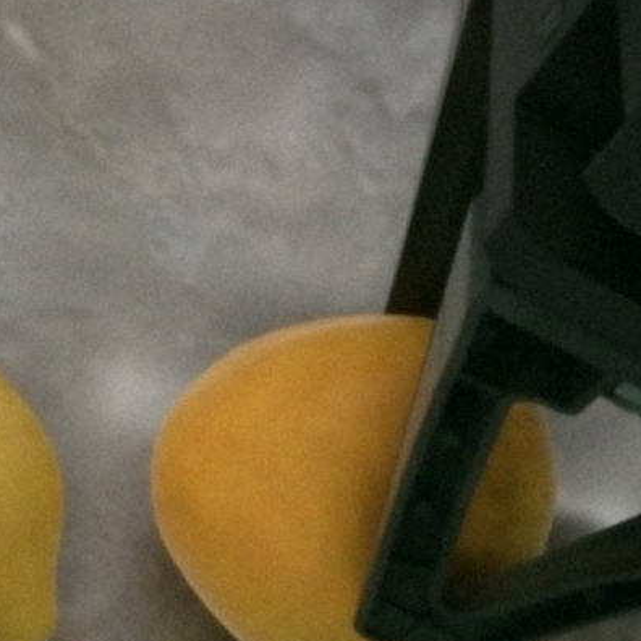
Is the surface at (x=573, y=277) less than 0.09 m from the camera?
No.
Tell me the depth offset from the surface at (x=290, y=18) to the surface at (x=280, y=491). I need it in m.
-0.100
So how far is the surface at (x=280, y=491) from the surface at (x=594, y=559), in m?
0.043
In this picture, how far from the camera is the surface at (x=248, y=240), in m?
0.328
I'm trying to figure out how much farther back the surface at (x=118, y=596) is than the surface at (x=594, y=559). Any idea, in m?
0.055
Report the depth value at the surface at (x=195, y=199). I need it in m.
0.331
